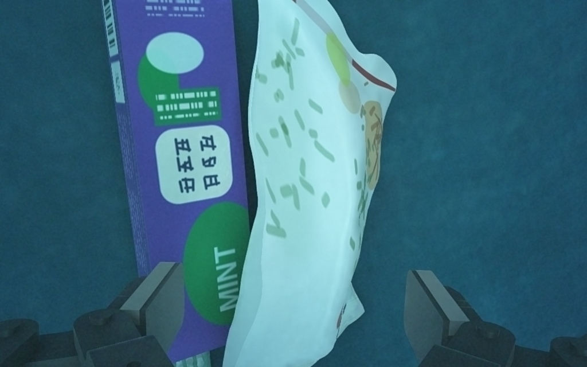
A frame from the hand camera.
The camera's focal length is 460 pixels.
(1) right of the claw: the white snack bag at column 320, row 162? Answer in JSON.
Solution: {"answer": true}
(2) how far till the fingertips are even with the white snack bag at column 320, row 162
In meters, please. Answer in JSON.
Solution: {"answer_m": 0.041}
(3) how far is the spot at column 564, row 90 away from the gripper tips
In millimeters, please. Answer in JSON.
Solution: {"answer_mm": 276}
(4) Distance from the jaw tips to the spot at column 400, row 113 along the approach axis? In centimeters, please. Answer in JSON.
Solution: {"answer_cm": 14.9}
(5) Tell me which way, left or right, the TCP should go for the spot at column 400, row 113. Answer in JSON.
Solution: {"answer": "right"}
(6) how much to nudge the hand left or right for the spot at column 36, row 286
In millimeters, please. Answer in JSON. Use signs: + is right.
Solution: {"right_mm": -139}
